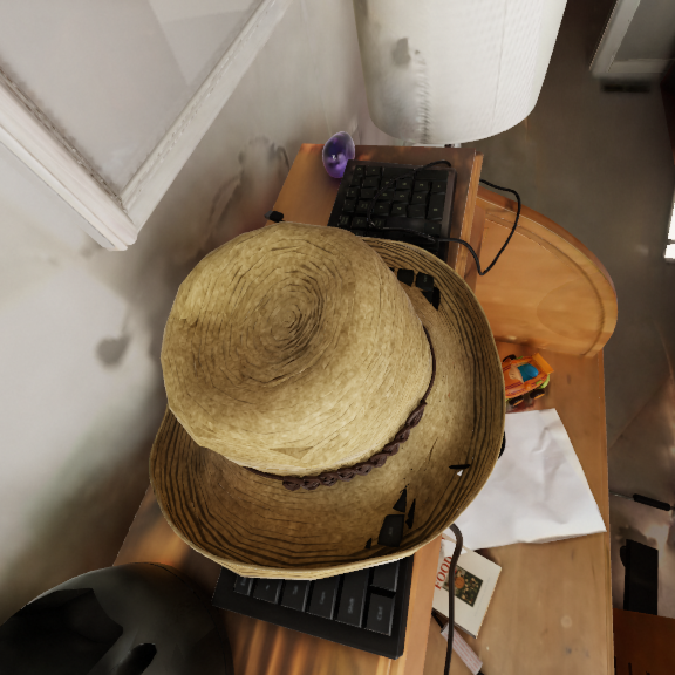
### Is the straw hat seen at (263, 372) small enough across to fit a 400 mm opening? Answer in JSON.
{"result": true}

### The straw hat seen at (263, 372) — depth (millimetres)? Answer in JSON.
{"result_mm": 193}

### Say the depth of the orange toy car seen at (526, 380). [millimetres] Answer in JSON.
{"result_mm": 673}

